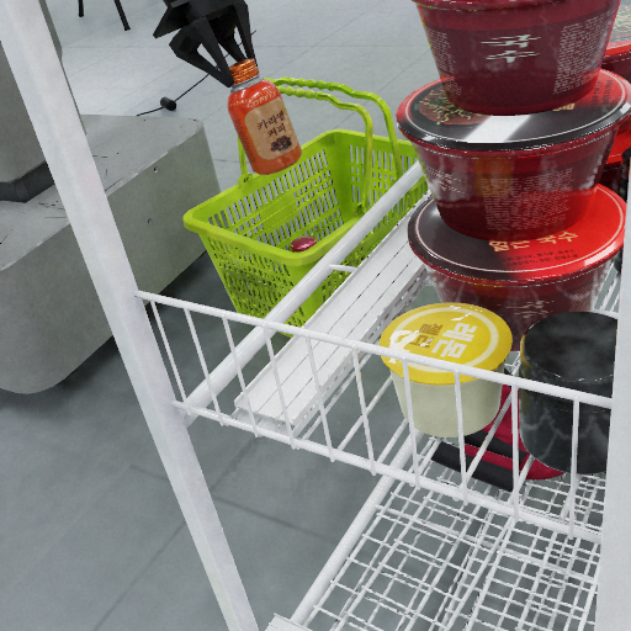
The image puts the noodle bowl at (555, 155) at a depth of 38 centimetres.
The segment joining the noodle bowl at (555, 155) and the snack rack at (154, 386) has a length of 24 centimetres.
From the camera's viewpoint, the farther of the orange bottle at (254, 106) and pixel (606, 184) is the orange bottle at (254, 106).
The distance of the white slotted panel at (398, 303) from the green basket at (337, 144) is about 84 centimetres.
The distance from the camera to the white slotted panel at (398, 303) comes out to 50 centimetres.
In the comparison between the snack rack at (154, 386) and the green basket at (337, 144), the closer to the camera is the snack rack.
